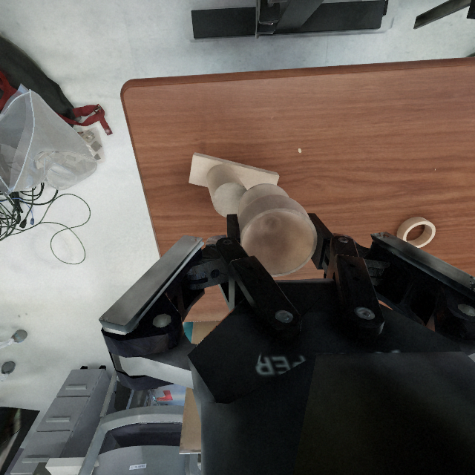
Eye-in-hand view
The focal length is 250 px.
In the wrist cam view, is the wooden ring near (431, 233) up or down from where the gripper points, and by how much?
[A] down: 2.9 inches
[B] up: 2.9 inches
Answer: [A] down: 2.9 inches
How should I move, left or right, to get my gripper in line with the wooden ring?
[A] left
[B] right
Answer: [B] right
How much farther forward along the tool axis is the wooden ring than the fingertips?
[A] 6.9 inches
[B] 4.7 inches
Answer: [B] 4.7 inches
